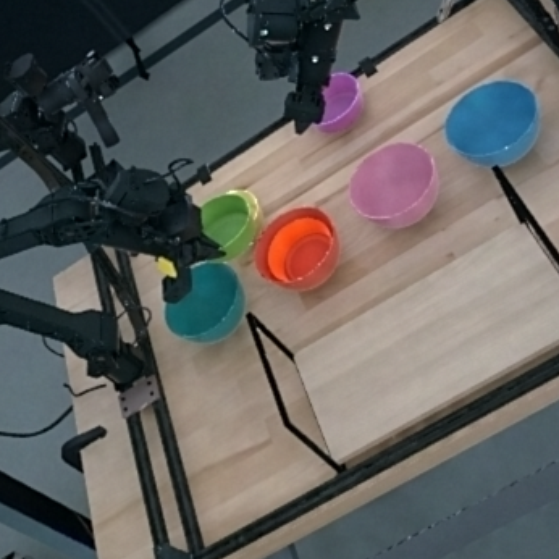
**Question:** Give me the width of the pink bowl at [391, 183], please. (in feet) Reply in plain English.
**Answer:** The pink bowl at [391, 183] has a width of 0.5 ft.

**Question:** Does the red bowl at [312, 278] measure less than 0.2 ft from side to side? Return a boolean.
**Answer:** False

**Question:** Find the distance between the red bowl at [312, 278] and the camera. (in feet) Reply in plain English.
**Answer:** The red bowl at [312, 278] has a depth from the camera of 5.1 ft.

